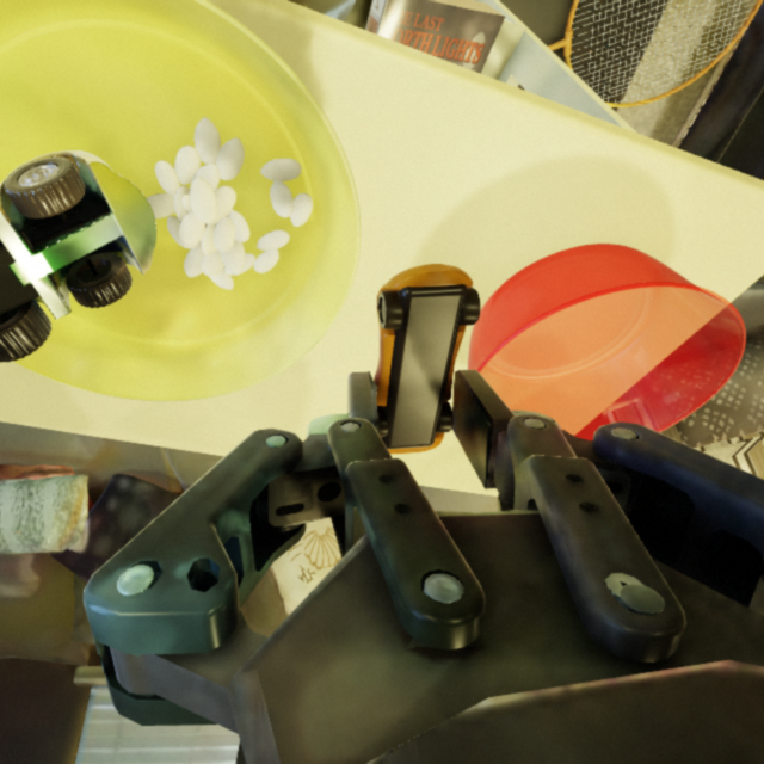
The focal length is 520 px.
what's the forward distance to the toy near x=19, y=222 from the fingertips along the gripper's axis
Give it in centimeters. About 3.5 centimeters.
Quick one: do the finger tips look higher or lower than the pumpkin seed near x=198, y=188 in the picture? Lower.
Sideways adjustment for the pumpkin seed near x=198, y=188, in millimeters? Left: 78 millimeters.
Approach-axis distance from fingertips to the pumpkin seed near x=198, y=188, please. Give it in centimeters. About 5.9 centimeters.
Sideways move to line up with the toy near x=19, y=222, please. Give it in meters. Left: 0.137 meters.
